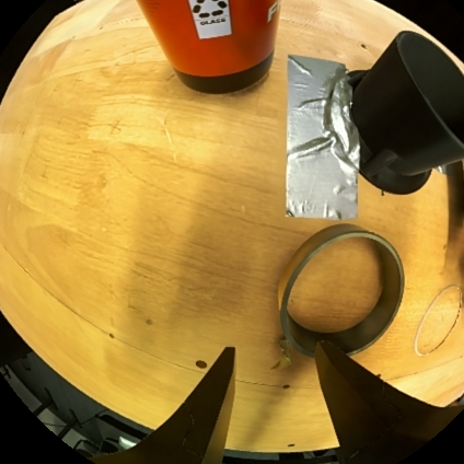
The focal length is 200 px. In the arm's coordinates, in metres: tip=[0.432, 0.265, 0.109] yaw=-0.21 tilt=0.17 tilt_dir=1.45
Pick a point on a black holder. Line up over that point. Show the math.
Black holder: at (387, 111)
Going straight down, the gripper lands at: (267, 309)
Gap right in the picture ≈ 0.059 m
Gap up in the picture ≈ 0.113 m
Picture right, in the arm's axes = (cos(yaw), sin(yaw)) = (cos(-0.21), sin(-0.21)) = (0.978, -0.208)
Picture up, in the arm's axes = (-sin(yaw), cos(yaw)) = (0.208, 0.978)
Move = gap right · picture right + gap up · picture up = 0.059 · (0.978, -0.208) + 0.113 · (0.208, 0.978) = (0.081, 0.098) m
Goal = tip + move = (0.432, 0.265) + (0.081, 0.098) = (0.513, 0.363) m
Length of the move = √(0.081² + 0.098²) = 0.127 m
Lined up before moving (within 0.02 m)? 0.127 ≥ 0.02, so no
